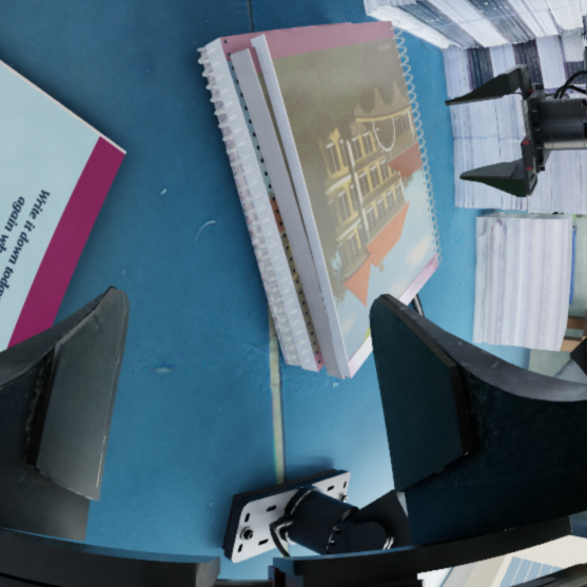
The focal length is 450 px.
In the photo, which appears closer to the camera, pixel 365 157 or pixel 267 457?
pixel 365 157

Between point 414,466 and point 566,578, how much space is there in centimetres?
7.9

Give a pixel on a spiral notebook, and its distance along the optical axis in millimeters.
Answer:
(345, 186), 364 millimeters

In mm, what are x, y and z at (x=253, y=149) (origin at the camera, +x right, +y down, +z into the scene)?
(-29, -107, 323)

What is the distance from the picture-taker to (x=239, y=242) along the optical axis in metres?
0.374

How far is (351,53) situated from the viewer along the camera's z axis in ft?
1.170

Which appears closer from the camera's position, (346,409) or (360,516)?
(360,516)

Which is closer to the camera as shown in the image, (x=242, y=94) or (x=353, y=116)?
(x=242, y=94)

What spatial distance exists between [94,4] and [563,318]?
994 millimetres

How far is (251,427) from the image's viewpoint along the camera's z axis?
413 millimetres

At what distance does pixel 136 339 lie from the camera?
30.4 cm

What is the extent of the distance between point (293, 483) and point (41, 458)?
43.2cm

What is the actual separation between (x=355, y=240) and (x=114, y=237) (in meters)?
0.200

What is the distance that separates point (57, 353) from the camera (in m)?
0.089

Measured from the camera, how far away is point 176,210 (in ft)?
1.046

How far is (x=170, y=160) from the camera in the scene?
12.14 inches

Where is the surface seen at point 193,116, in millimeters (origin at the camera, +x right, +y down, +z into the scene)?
(-75, -134, 320)

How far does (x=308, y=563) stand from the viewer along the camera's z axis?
71 mm
